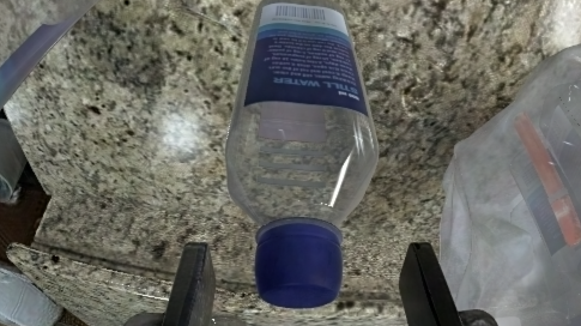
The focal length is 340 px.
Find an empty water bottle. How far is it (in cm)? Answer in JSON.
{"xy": [286, 148], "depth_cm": 11.9}
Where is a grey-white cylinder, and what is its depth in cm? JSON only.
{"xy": [1, 163], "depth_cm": 130.7}
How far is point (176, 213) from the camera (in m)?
0.41
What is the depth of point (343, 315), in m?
0.36
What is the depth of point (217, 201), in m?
0.39
